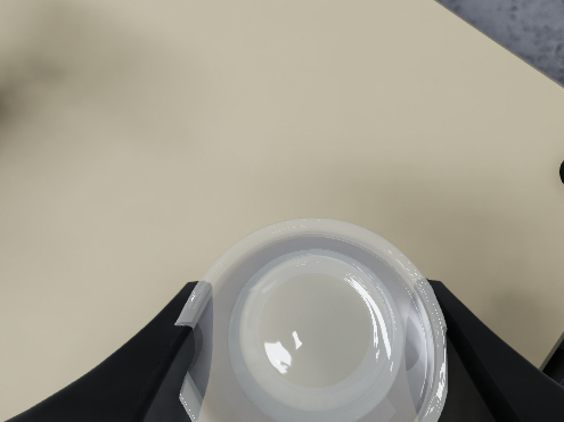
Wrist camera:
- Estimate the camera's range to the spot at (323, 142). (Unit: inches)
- 7.3 in
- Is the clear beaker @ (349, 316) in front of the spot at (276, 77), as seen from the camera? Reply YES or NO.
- YES
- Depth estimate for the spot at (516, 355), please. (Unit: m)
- 0.090 m
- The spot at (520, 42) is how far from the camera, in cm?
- 20.5 cm
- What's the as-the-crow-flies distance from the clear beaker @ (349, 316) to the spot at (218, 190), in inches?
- 2.8 in
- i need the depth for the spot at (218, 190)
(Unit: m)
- 0.185 m
